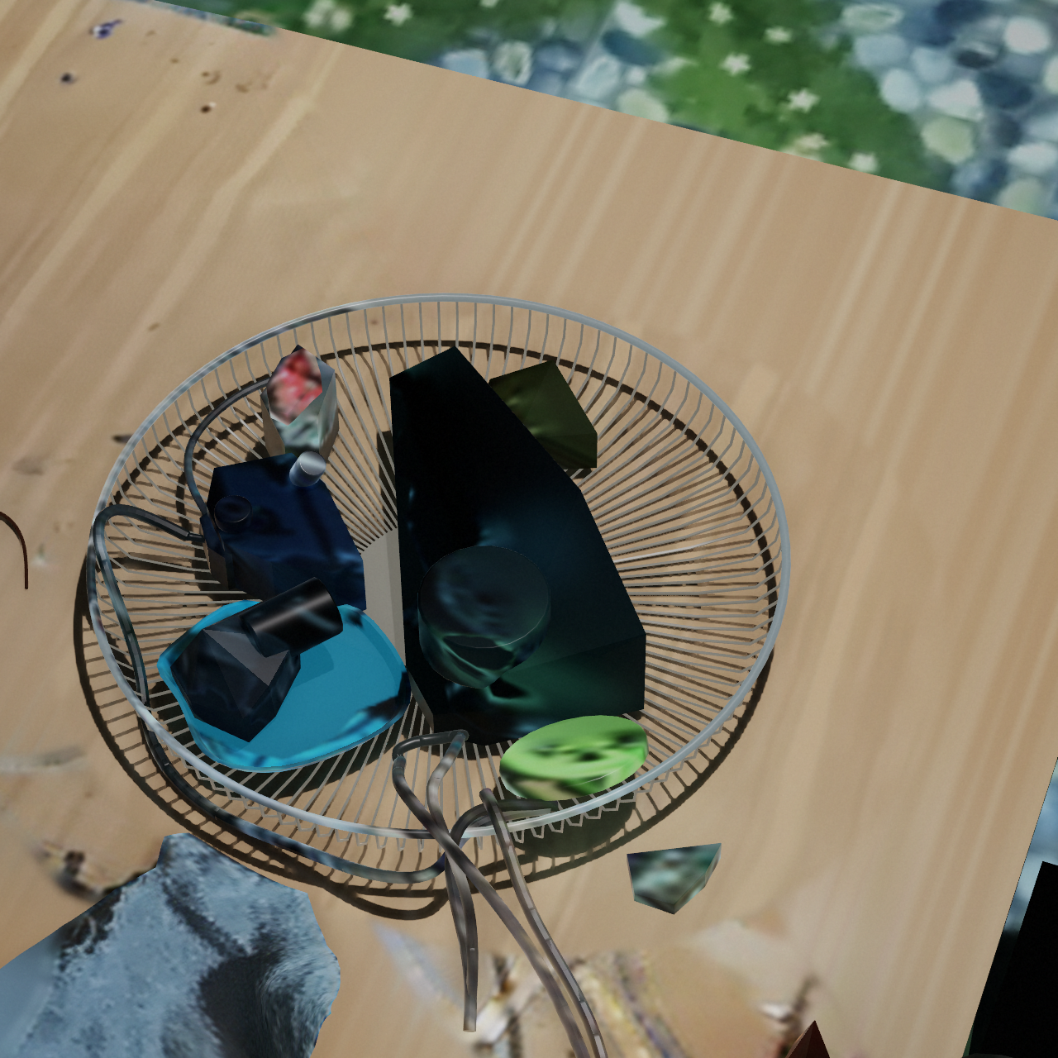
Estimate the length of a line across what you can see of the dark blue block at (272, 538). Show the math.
Physical span ~ 7.0 cm
Endpoints: (203, 548), (347, 529)
Apparent span = sqrt((347 - 203)**2 + (548 - 529)**2) = 145 px
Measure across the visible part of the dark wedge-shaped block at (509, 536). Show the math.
Physical span ~ 9.6 cm
Endpoints: (400, 562), (593, 517)
Apparent span = sqrt((593 - 400)**2 + (562 - 517)**2) = 198 px
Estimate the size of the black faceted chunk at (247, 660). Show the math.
Physical span ~ 8.3 cm
Endpoints: (199, 719), (317, 578)
Apparent span = sqrt((317 - 199)**2 + (719 - 578)**2) = 184 px
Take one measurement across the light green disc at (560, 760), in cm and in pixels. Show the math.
Physical span ~ 6.8 cm
Endpoints: (499, 773), (648, 743)
Apparent span = sqrt((648 - 499)**2 + (773 - 743)**2) = 152 px
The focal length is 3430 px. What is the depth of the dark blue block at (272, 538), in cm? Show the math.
Distance from the camera = focal length * physical span / apparent span = 3430 * 7.0 / 145 = 165.6 cm
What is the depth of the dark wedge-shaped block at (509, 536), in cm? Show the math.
Distance from the camera = focal length * physical span / apparent span = 3430 * 9.6 / 198 = 166.3 cm
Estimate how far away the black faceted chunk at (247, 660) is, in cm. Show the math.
Distance from the camera = focal length * physical span / apparent span = 3430 * 8.3 / 184 = 154.7 cm
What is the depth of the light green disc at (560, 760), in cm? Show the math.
Distance from the camera = focal length * physical span / apparent span = 3430 * 6.8 / 152 = 153.4 cm
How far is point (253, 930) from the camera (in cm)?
149.3
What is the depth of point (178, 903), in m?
1.507
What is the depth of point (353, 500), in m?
1.658
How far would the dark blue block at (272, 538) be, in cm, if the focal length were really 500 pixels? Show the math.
Distance from the camera = focal length * physical span / apparent span = 500 * 7.0 / 145 = 24.1 cm
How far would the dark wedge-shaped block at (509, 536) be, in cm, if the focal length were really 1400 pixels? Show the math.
Distance from the camera = focal length * physical span / apparent span = 1400 * 9.6 / 198 = 67.9 cm
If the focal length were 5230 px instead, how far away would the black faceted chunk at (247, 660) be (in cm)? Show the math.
Distance from the camera = focal length * physical span / apparent span = 5230 * 8.3 / 184 = 235.9 cm
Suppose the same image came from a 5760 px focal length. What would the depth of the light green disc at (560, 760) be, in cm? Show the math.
Distance from the camera = focal length * physical span / apparent span = 5760 * 6.8 / 152 = 257.7 cm
